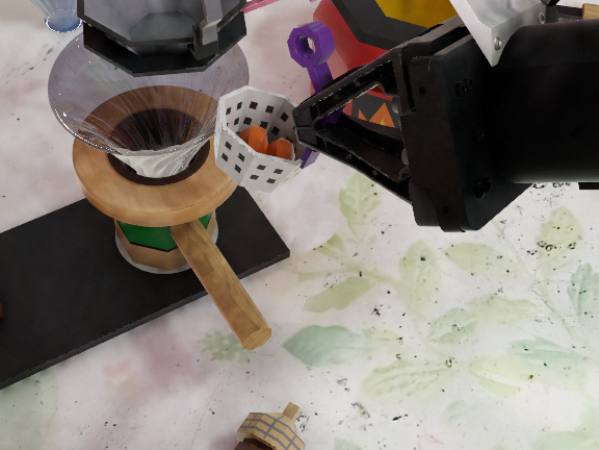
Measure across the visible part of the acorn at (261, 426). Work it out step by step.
True size ≈ 3.1 cm
Opposite edges: (241, 426), (297, 426)
Size in the image = 297 − 241 = 56 px
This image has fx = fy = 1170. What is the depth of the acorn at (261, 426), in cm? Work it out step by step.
Depth = focal length × true size ÷ size in the image = 1170 × 3.1 ÷ 56 = 64.8 cm
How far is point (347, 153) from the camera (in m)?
0.48
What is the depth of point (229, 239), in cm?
75.1
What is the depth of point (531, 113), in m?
0.41
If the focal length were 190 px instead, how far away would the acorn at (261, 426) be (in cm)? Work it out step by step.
Depth = focal length × true size ÷ size in the image = 190 × 3.1 ÷ 56 = 10.5 cm
